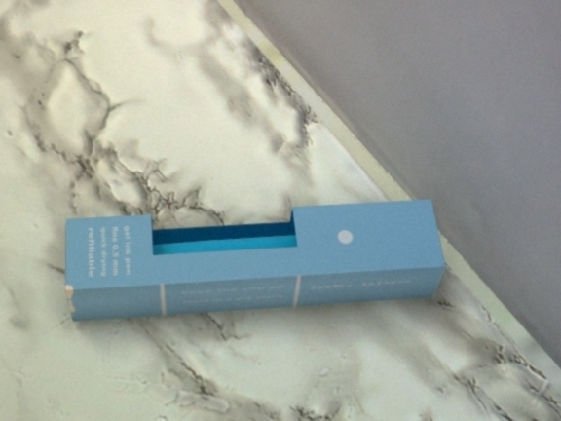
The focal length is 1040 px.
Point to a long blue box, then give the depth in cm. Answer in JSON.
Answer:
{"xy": [390, 234], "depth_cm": 46.3}

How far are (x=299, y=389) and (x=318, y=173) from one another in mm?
115

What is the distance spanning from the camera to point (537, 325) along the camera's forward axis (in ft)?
1.602

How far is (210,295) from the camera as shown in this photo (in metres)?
0.456

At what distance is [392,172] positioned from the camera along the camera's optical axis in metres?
0.540

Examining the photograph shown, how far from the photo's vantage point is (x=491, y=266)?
499 mm

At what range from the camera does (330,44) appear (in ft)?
1.744

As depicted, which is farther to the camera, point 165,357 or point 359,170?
point 359,170

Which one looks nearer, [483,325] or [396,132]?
[483,325]

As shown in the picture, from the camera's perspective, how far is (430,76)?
0.466 m

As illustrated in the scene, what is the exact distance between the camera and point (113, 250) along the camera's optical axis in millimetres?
450

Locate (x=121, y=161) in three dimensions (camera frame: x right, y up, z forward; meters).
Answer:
(-0.079, 0.024, 0.513)

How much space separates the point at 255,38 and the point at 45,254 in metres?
0.178

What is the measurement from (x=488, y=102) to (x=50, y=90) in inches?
8.99

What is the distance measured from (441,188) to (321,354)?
0.105 meters

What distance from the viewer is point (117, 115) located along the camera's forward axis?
528 mm

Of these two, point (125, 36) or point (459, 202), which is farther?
point (125, 36)

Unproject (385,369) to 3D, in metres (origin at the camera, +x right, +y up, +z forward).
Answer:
(0.047, -0.071, 0.461)
